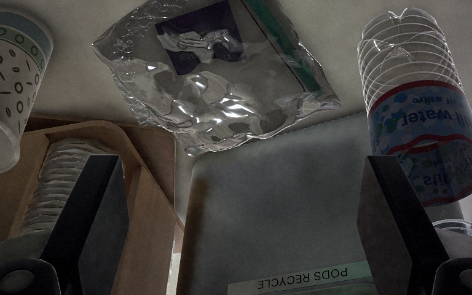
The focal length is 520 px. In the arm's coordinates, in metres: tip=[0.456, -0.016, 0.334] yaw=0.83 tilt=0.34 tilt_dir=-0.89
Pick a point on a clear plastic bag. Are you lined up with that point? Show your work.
Clear plastic bag: at (235, 47)
Spot straight below the gripper: above the image
Error right in the image ≈ -0.015 m
Error up in the image ≈ -0.141 m
Image right, in the arm's axes = (cos(yaw), sin(yaw)) = (cos(0.83), sin(0.83)) = (0.675, 0.738)
Image up, in the arm's axes = (-sin(yaw), cos(yaw)) = (-0.738, 0.675)
Move = error right × image right + error up × image up = -0.015 × (0.675, 0.738) + (-0.141) × (-0.738, 0.675) = (0.094, -0.106) m
Target = tip + move = (0.456, -0.016) + (0.094, -0.106) = (0.550, -0.122) m
Length of the move = √(0.094² + (-0.106)²) = 0.142 m
Lined up (within 0.02 m)? 0.142 ≥ 0.02, so no
